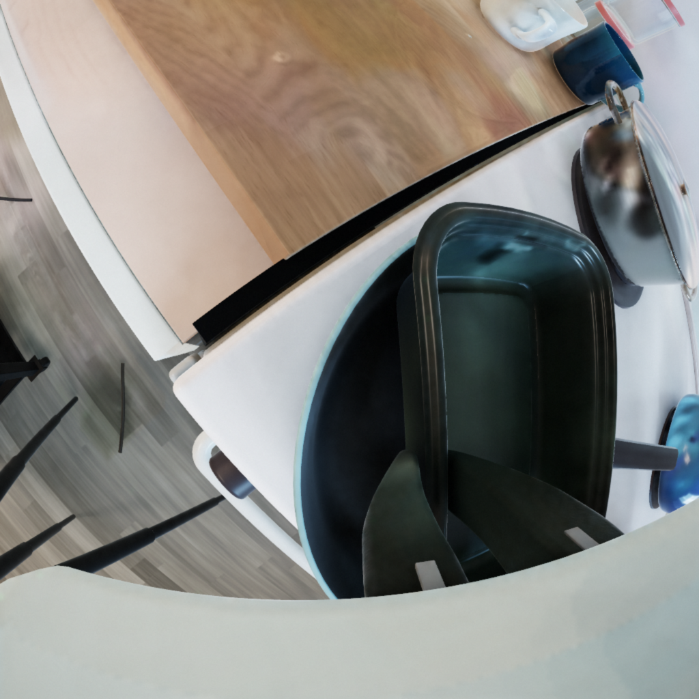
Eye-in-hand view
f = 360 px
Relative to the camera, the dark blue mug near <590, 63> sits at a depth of 254 mm.
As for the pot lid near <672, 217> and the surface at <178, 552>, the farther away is the surface at <178, 552>.
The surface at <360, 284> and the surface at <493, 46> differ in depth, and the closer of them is the surface at <360, 284>.
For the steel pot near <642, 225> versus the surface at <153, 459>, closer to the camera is the steel pot near <642, 225>.
